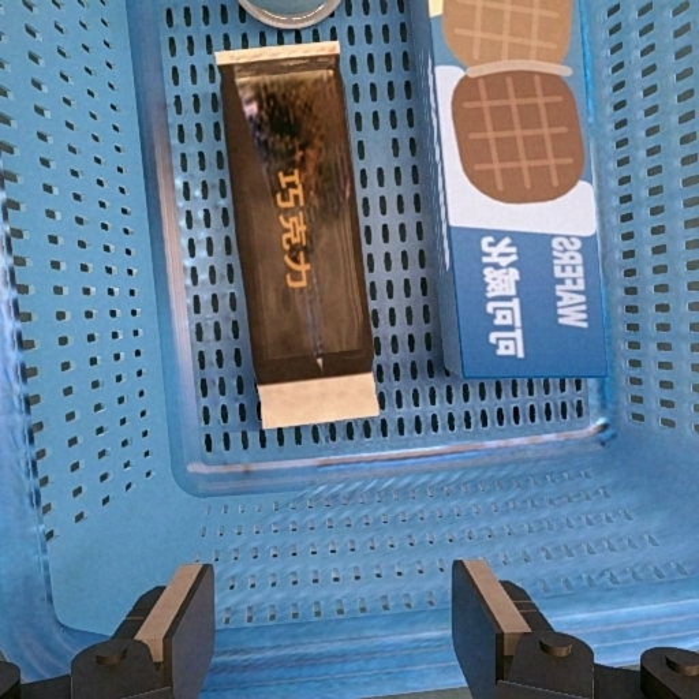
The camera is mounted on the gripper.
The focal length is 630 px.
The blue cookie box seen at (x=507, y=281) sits 22.4 cm from the camera.
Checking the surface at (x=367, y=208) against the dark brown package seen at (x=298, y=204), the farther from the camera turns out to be the surface at (x=367, y=208).
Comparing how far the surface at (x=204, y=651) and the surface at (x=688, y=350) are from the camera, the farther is the surface at (x=688, y=350).
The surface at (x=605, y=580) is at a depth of 19.3 cm.
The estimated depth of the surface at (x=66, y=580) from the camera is 18.4 cm.
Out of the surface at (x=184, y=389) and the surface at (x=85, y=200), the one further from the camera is the surface at (x=184, y=389).
